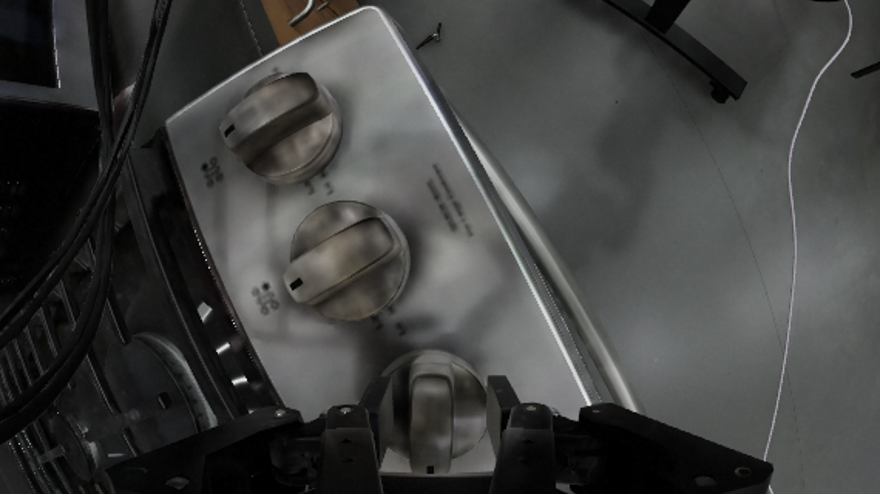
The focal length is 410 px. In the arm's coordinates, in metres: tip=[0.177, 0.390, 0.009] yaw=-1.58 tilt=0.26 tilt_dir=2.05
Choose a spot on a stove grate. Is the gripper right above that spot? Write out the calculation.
Stove grate: at (147, 190)
Going straight down, the gripper lands at: (442, 394)
Error right in the picture ≈ -0.150 m
Error up in the picture ≈ 0.087 m
Picture right, in the arm's axes = (cos(yaw), sin(yaw)) = (cos(-1.58), sin(-1.58)) = (-0.009, -1.000)
Picture up, in the arm's axes = (-sin(yaw), cos(yaw)) = (1.000, -0.009)
Move = error right * picture right + error up * picture up = -0.150 * (-0.009, -1.000) + 0.087 * (1.000, -0.009) = (0.088, 0.149) m
Target = tip + move = (0.177, 0.390) + (0.088, 0.149) = (0.265, 0.539) m
Distance to move = sqrt(0.088^2 + 0.149^2) = 0.173 m
Lined up (within 0.02 m)? 0.173 >= 0.02, so no
